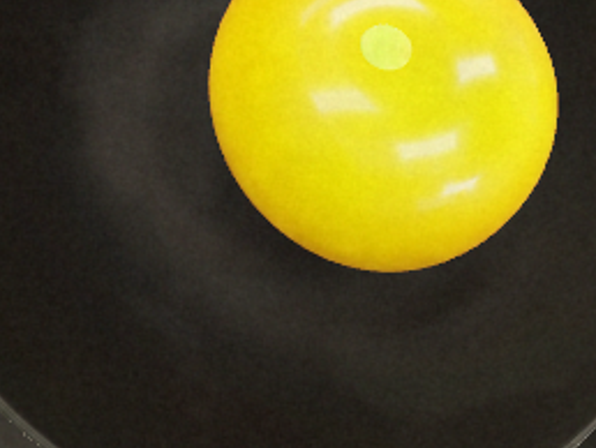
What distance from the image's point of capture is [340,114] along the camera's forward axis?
8.0 centimetres

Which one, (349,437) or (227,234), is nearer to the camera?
(349,437)

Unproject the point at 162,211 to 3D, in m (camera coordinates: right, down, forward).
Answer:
(-0.034, -0.003, 0.127)

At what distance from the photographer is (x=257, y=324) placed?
0.414 ft

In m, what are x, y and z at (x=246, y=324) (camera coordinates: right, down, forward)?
(-0.013, 0.025, 0.125)

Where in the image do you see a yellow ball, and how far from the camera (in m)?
[319,93], 0.080 m

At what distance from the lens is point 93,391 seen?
0.087 m

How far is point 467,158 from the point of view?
0.081 metres

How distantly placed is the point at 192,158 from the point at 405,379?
0.255 feet

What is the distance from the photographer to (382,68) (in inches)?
3.05

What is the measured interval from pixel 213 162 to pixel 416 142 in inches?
2.63

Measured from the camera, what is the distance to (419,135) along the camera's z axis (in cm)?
7.9

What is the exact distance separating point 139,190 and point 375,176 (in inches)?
2.68

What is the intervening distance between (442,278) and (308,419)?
0.053 m

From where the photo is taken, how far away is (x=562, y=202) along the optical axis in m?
0.126

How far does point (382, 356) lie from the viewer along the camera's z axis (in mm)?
124
